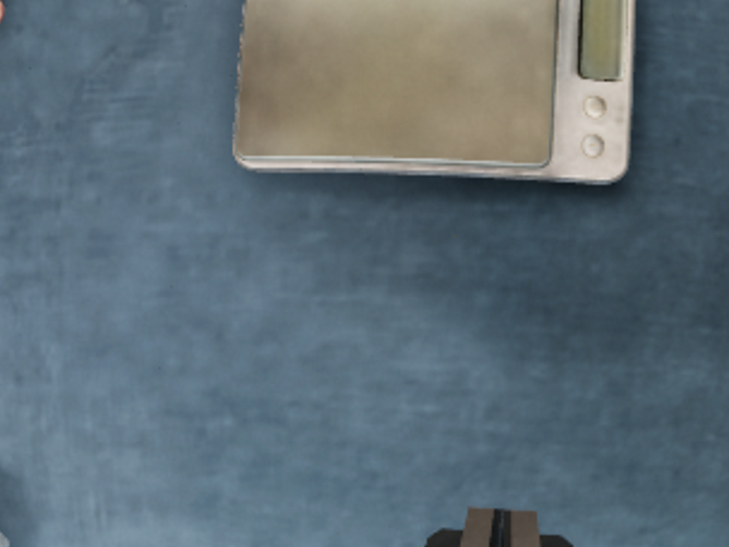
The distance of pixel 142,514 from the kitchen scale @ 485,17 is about 207 millimetres.
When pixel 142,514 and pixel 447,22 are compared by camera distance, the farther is pixel 142,514.
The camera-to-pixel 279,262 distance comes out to 258 millimetres.
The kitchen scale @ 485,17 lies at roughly 224 millimetres from the camera.
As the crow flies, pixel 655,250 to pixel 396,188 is 84 millimetres.
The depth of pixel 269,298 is 260 millimetres.
